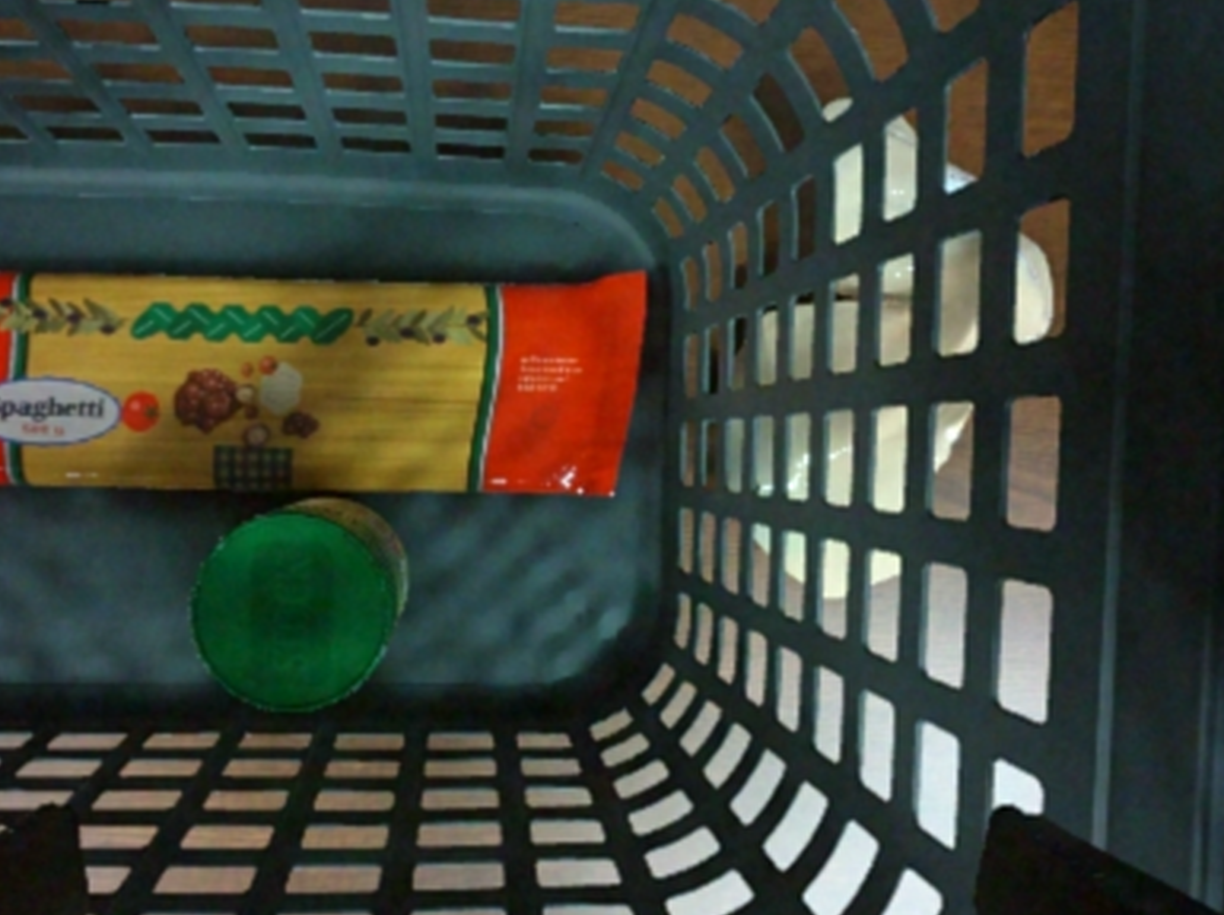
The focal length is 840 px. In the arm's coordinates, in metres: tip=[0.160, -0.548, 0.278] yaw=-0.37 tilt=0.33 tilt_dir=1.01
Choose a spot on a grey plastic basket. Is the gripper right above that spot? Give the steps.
Grey plastic basket: pixel (1203, 602)
Where the gripper would land: (481, 552)
Error right in the picture ≈ 0.101 m
Error up in the picture ≈ 0.022 m (as if seen from straight overhead; perspective puts the point's pixel below the landing spot)
Picture right, in the arm's axes = (cos(yaw), sin(yaw)) = (cos(-0.37), sin(-0.37)) = (0.932, -0.362)
Picture up, in the arm's axes = (-sin(yaw), cos(yaw)) = (0.362, 0.932)
Move = error right * picture right + error up * picture up = 0.101 * (0.932, -0.362) + 0.022 * (0.362, 0.932) = (0.102, -0.016) m
Goal = tip + move = (0.160, -0.548) + (0.102, -0.016) = (0.262, -0.564) m
Length of the move = sqrt(0.102^2 + (-0.016)^2) = 0.103 m
Lined up (within 0.02 m)? 0.103 >= 0.02, so no
